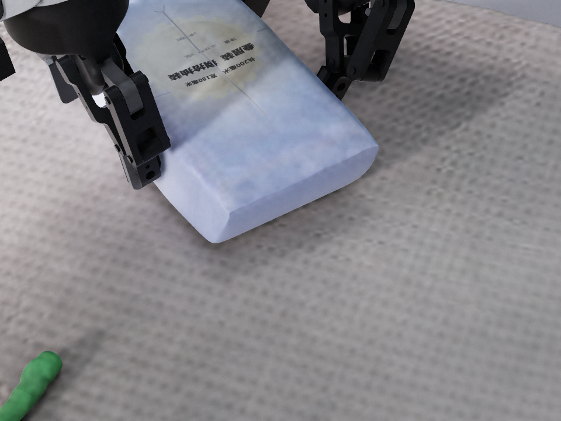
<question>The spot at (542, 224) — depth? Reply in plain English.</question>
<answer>Around 1140 millimetres.</answer>
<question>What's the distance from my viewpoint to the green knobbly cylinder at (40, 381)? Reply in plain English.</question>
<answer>Around 1018 millimetres.</answer>
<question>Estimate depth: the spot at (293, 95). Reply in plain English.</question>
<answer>I'd estimate 1120 millimetres.</answer>
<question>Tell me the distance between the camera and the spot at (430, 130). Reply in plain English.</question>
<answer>Close to 1199 millimetres.</answer>
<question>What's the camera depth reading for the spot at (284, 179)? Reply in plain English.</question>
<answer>Estimated at 1088 millimetres.</answer>
